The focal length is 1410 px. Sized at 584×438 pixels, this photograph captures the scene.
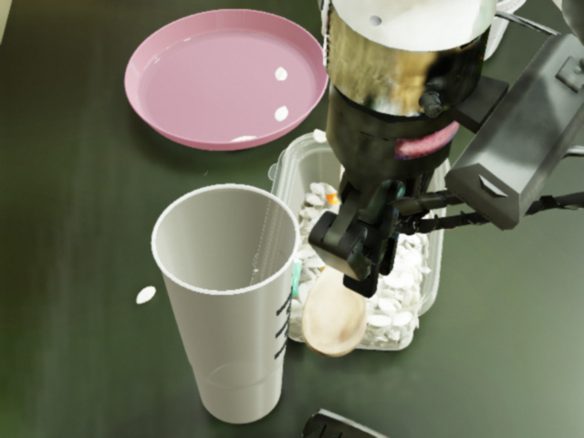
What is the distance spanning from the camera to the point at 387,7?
707 mm

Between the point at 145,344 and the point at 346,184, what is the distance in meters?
0.341

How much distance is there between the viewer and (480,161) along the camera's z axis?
0.725 meters

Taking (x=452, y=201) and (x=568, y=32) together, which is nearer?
(x=452, y=201)

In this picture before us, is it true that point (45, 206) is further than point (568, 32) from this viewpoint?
No

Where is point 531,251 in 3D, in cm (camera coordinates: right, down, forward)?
(19.4, 2.6, 114.7)

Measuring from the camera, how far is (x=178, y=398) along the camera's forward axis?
3.469ft

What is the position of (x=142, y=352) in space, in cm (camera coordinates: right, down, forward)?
(-11.5, 10.3, 108.8)

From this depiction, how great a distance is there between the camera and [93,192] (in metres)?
1.210

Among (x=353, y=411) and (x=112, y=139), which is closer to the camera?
(x=353, y=411)

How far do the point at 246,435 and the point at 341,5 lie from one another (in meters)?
0.409

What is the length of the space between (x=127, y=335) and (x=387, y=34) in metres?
0.462

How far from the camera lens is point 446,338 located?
1087 mm

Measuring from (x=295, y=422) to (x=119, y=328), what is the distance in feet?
0.542

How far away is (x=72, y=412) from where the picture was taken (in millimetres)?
1051

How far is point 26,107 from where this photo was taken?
4.229ft

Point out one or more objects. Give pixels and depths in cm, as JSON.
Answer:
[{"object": "tall plastic cup", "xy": [232, 264], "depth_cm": 101.1}, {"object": "round shallow tray", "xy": [224, 63], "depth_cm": 131.4}]

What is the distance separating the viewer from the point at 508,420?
3.391ft
